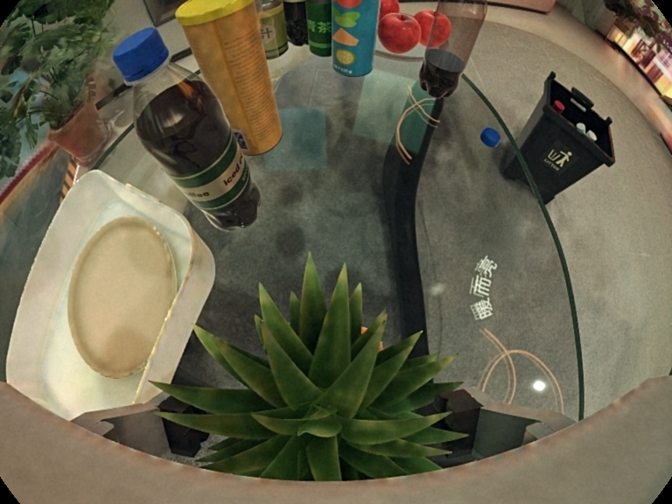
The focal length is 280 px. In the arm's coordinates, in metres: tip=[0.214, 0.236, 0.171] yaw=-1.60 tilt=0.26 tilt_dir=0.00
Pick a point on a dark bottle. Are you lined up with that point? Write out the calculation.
Dark bottle: at (220, 175)
Spot straight below the gripper: (329, 366)
Offset right in the image ≈ -0.079 m
Offset up in the image ≈ 0.146 m
Image right, in the arm's axes = (cos(yaw), sin(yaw)) = (cos(-1.60), sin(-1.60)) = (-0.029, -1.000)
Image up, in the arm's axes = (-sin(yaw), cos(yaw)) = (1.000, -0.029)
Move = offset right × image right + offset up × image up = -0.079 × (-0.029, -1.000) + 0.146 × (1.000, -0.029) = (0.148, 0.075) m
New position = tip + move = (0.214, 0.236) + (0.148, 0.075) = (0.362, 0.311) m
Length of the move = √(0.148² + 0.075²) = 0.166 m
Lined up (within 0.02 m)? 0.166 ≥ 0.02, so no
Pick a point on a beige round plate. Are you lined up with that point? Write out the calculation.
Beige round plate: at (139, 261)
Spot straight below the gripper: (329, 366)
Offset right in the image ≈ -0.230 m
Offset up in the image ≈ 0.107 m
Image right, in the arm's axes = (cos(yaw), sin(yaw)) = (cos(-1.60), sin(-1.60)) = (-0.029, -1.000)
Image up, in the arm's axes = (-sin(yaw), cos(yaw)) = (1.000, -0.029)
Move = offset right × image right + offset up × image up = -0.230 × (-0.029, -1.000) + 0.107 × (1.000, -0.029) = (0.114, 0.227) m
New position = tip + move = (0.214, 0.236) + (0.114, 0.227) = (0.328, 0.463) m
Length of the move = √(0.114² + 0.227²) = 0.254 m
Lined up (within 0.02 m)? 0.254 ≥ 0.02, so no
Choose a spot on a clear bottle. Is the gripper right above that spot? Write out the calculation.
Clear bottle: at (460, 24)
Spot straight below the gripper: (329, 366)
Offset right in the image ≈ 0.163 m
Offset up in the image ≈ 0.356 m
Image right, in the arm's axes = (cos(yaw), sin(yaw)) = (cos(-1.60), sin(-1.60)) = (-0.029, -1.000)
Image up, in the arm's axes = (-sin(yaw), cos(yaw)) = (1.000, -0.029)
Move = offset right × image right + offset up × image up = 0.163 × (-0.029, -1.000) + 0.356 × (1.000, -0.029) = (0.351, -0.173) m
New position = tip + move = (0.214, 0.236) + (0.351, -0.173) = (0.565, 0.063) m
Length of the move = √(0.351² + (-0.173)²) = 0.391 m
Lined up (within 0.02 m)? 0.391 ≥ 0.02, so no
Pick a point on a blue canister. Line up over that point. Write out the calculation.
Blue canister: at (358, 51)
Spot straight below the gripper: (329, 366)
Offset right in the image ≈ 0.046 m
Offset up in the image ≈ 0.406 m
Image right, in the arm's axes = (cos(yaw), sin(yaw)) = (cos(-1.60), sin(-1.60)) = (-0.029, -1.000)
Image up, in the arm's axes = (-sin(yaw), cos(yaw)) = (1.000, -0.029)
Move = offset right × image right + offset up × image up = 0.046 × (-0.029, -1.000) + 0.406 × (1.000, -0.029) = (0.405, -0.058) m
New position = tip + move = (0.214, 0.236) + (0.405, -0.058) = (0.619, 0.178) m
Length of the move = √(0.405² + (-0.058)²) = 0.409 m
Already lined up (within 0.02 m)? 0.409 ≥ 0.02, so no
